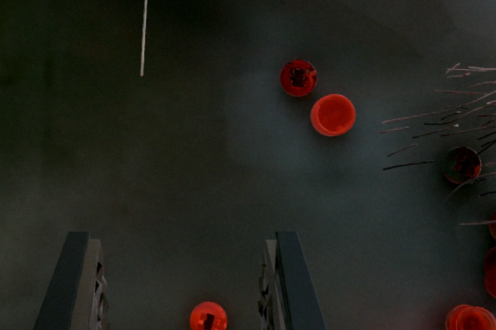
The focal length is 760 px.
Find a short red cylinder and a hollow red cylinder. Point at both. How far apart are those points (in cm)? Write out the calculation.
Short red cylinder: at (309, 74), depth ≈ 26.7 cm
Hollow red cylinder: at (334, 115), depth ≈ 27.0 cm
Difference in the image plane ≈ 1.7 cm
Depth difference = 27.0 − 26.7 = 0.3 cm
Total distance = √(difference in the image plane² + depth difference²) = √(1.7² + 0.3²) = 1.7 cm
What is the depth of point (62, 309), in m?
0.123
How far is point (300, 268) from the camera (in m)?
0.133
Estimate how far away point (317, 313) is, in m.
0.122
